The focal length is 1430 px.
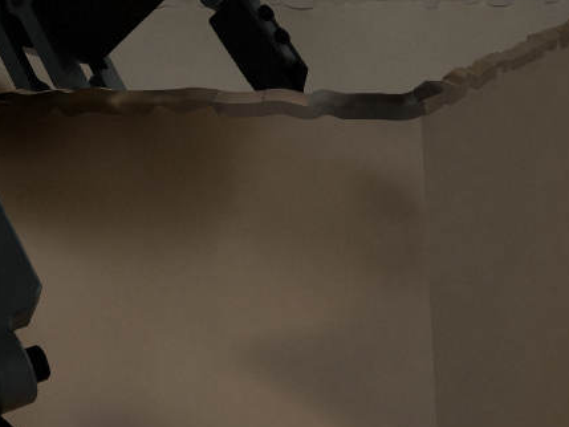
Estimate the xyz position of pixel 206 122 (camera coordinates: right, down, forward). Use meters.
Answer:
(-0.018, -0.021, 0.338)

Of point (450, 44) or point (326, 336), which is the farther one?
point (450, 44)

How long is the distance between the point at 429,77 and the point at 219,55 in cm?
9.6

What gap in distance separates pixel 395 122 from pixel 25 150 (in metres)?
0.095

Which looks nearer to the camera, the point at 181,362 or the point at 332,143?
the point at 332,143

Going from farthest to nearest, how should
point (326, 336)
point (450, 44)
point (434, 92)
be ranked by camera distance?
point (450, 44) > point (326, 336) > point (434, 92)

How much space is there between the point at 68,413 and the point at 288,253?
3.05 inches

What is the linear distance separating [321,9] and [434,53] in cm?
5.3

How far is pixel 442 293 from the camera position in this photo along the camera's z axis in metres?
0.340

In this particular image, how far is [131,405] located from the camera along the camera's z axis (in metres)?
0.364

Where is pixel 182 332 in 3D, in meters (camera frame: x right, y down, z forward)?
(-0.025, 0.029, 0.354)

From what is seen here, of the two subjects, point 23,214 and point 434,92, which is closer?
point 434,92

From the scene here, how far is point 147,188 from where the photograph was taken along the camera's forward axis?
13.66 inches

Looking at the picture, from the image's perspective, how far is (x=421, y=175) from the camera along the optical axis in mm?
324

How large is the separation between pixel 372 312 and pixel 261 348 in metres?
0.030

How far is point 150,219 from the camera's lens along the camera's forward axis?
0.349 metres

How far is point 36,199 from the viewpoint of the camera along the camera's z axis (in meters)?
0.357

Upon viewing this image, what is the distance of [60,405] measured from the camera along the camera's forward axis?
1.216 feet

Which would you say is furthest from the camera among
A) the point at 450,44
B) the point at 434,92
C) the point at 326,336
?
the point at 450,44

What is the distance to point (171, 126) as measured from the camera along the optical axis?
13.41 inches

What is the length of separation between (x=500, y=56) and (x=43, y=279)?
0.444ft

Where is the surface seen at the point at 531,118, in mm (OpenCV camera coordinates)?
(72, -28, 419)

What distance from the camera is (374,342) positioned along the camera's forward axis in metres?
0.338
